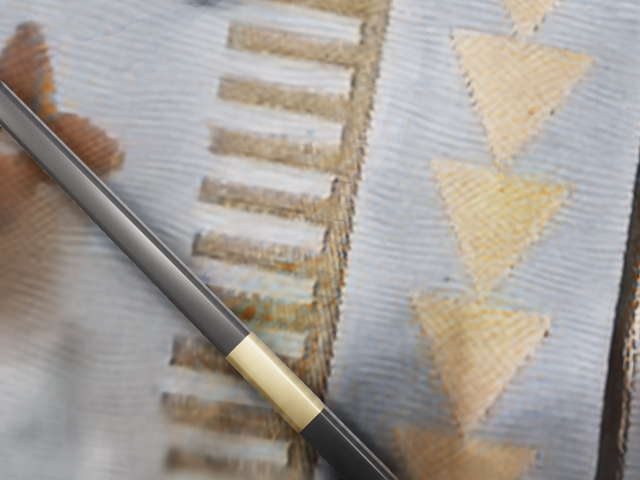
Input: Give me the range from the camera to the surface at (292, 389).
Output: 134 mm
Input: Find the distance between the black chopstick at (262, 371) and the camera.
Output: 134 mm
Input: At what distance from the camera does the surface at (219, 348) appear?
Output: 134 mm
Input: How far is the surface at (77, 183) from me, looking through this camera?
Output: 135 mm
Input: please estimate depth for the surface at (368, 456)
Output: 134 mm
